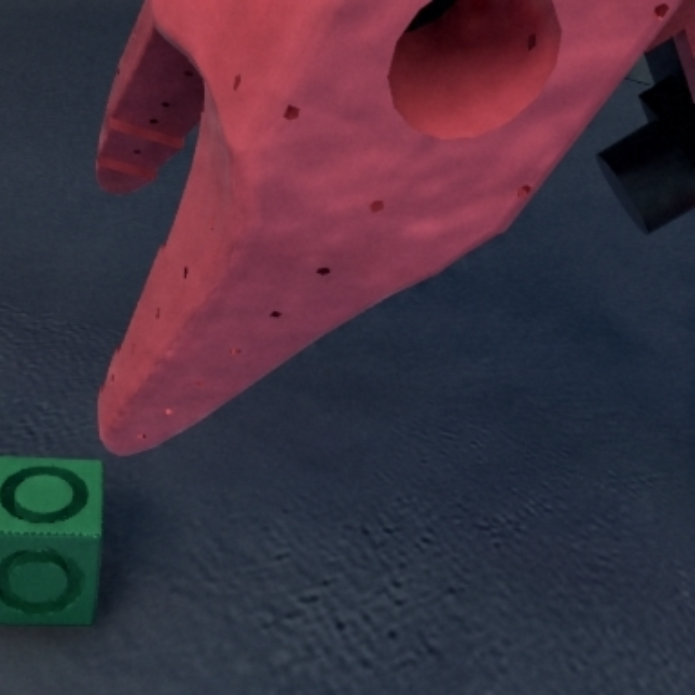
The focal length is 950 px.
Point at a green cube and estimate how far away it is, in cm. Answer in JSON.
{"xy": [51, 516], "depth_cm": 17.2}
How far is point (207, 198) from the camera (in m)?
0.100
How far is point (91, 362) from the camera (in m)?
0.259
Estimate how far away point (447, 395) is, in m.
0.270
